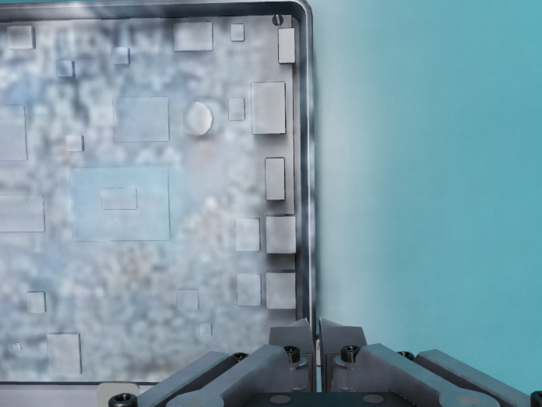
**Question:** For the log: distance between the spot at [262, 251] and the spot at [104, 366]? Answer in millimeters.
**Answer:** 74 mm

**Question:** What distance separates the spot at [536, 136] from the camera? Answer in millimeters.
**Answer:** 236 mm

**Question:** i need the depth for the spot at [121, 274]
Answer in millimeters.
**Answer:** 234 mm

**Question:** Find the depth of the spot at [262, 251]. Answer in millimeters.
**Answer:** 230 mm

**Question:** What is the distance between the camera and the spot at [104, 366]? Answer in millimeters.
**Answer:** 239 mm

**Question:** Is the spot at [408, 39] less than 100 mm away from where the picture was taken?
**Answer:** no

**Question:** How far from the camera would you say the spot at [304, 135] is? Answer in millimeters.
**Answer:** 221 mm

